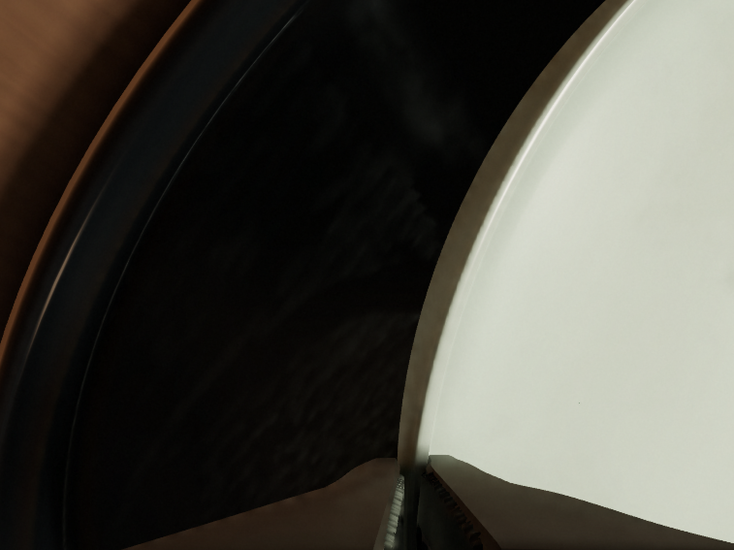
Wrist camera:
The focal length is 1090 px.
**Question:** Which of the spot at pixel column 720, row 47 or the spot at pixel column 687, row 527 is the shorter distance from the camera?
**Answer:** That would be the spot at pixel column 720, row 47.

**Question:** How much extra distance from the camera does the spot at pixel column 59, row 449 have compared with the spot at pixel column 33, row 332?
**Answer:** Something like 1.1 in.

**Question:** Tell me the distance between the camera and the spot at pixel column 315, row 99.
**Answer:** Around 7.8 in.

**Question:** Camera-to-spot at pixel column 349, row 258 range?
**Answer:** 8.8 in or so.

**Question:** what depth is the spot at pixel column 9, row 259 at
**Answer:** Roughly 7.7 in.

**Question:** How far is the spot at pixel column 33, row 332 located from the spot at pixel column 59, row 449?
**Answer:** About 1.4 in.

